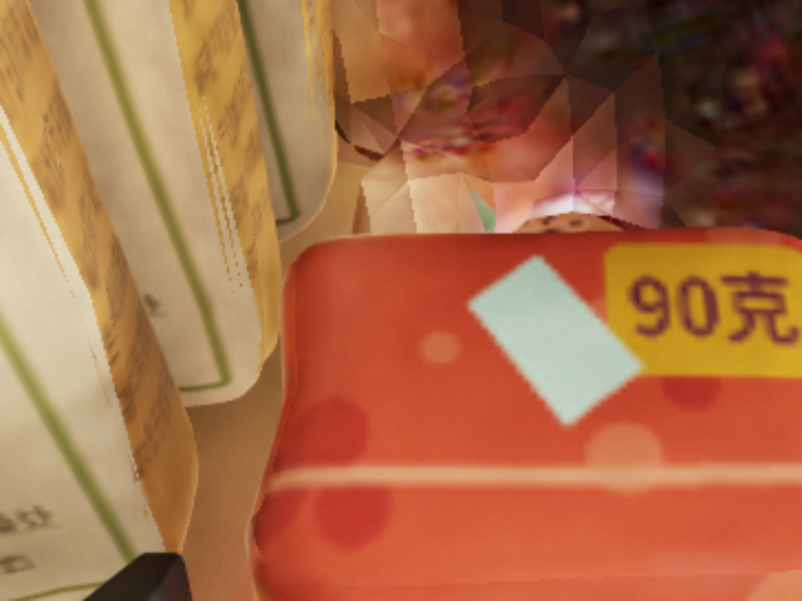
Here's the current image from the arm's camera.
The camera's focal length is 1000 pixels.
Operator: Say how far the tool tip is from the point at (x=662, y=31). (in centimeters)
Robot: approximately 9.4 cm
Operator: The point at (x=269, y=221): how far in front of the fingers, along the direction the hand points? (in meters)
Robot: approximately 0.068 m
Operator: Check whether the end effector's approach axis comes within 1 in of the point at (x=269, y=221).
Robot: no
